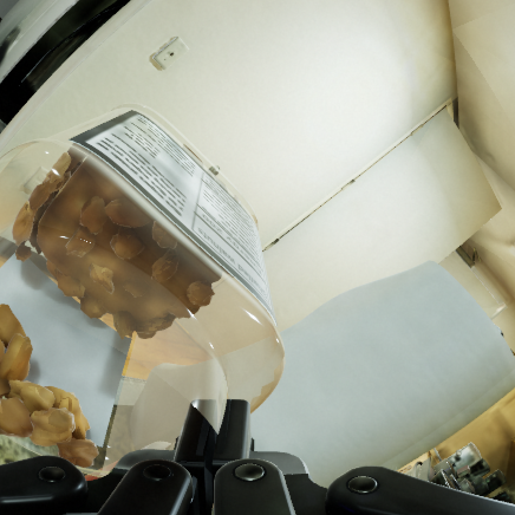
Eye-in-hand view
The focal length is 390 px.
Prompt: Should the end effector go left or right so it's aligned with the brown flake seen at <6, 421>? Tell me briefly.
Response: Looks like left.

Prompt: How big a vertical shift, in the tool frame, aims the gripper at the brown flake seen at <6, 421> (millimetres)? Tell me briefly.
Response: Around 14 mm down, I think.

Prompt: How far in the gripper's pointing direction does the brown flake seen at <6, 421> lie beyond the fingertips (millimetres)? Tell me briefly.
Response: 11 mm.

